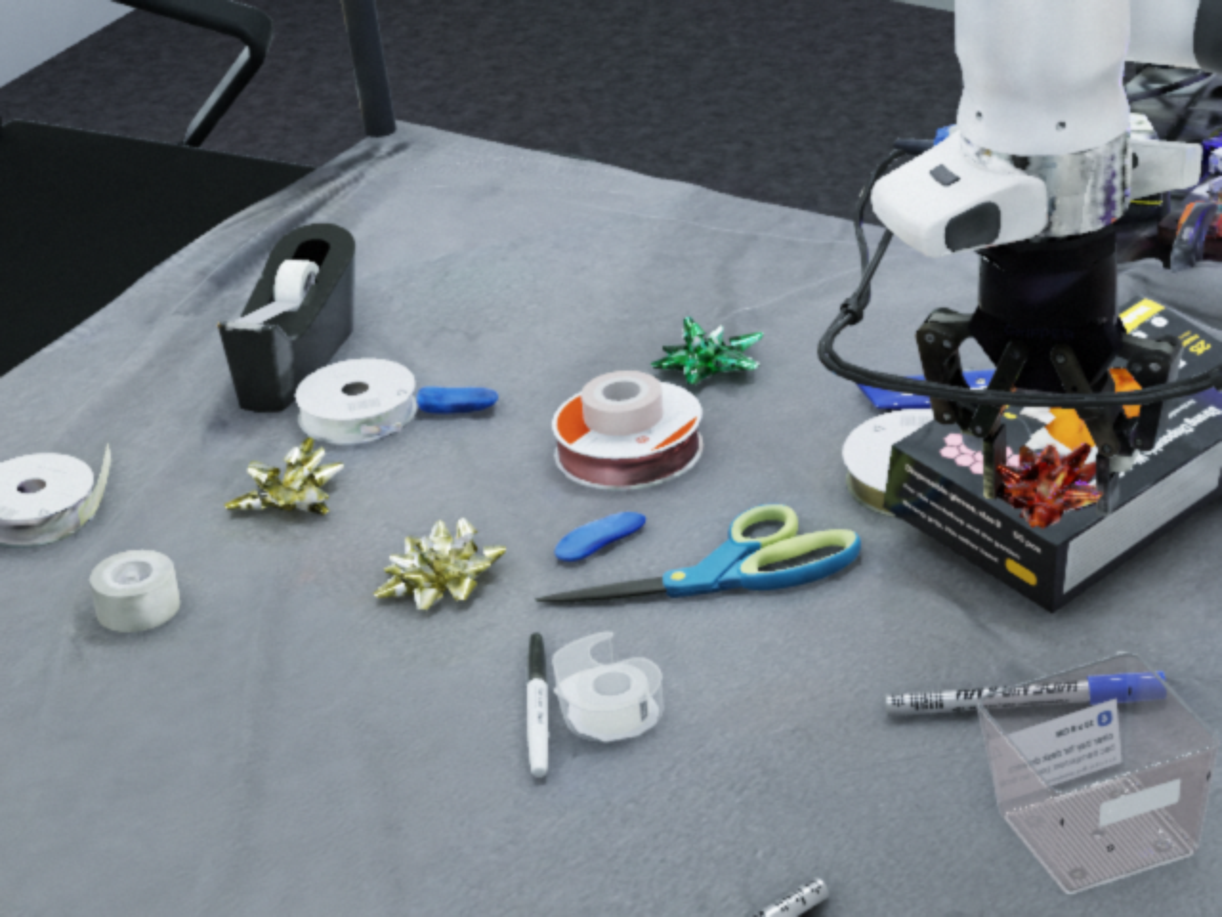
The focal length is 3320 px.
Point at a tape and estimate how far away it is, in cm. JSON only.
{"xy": [287, 277], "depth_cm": 232.2}
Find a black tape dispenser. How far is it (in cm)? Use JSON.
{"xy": [258, 352], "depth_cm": 226.2}
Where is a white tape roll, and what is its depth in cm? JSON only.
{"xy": [147, 600], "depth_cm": 206.3}
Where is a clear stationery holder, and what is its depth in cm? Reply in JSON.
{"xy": [1131, 746], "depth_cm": 184.4}
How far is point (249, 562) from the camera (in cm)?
213.0
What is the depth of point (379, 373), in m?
2.28
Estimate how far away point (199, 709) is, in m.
2.00
